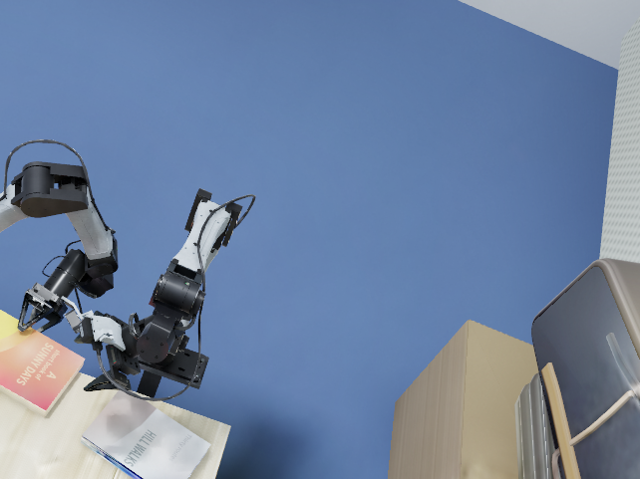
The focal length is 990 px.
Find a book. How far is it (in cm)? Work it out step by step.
Location: (23, 354)
Opposite edges: (0, 392), (36, 330)
Size in the image = √((36 − 0)² + (392 − 330)²) = 72 px
Real size ≈ 15.3 cm
Distance = focal length × real size / size in the image = 990 × 15.3 / 72 = 210.4 cm
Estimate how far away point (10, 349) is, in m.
2.042
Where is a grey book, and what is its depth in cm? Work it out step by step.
Location: (122, 434)
Opposite edges: (100, 412), (191, 474)
Size in the image = √((191 − 100)² + (474 − 412)²) = 110 px
Real size ≈ 22.4 cm
Distance = focal length × real size / size in the image = 990 × 22.4 / 110 = 201.6 cm
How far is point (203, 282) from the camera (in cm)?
174.6
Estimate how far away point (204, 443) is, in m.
2.031
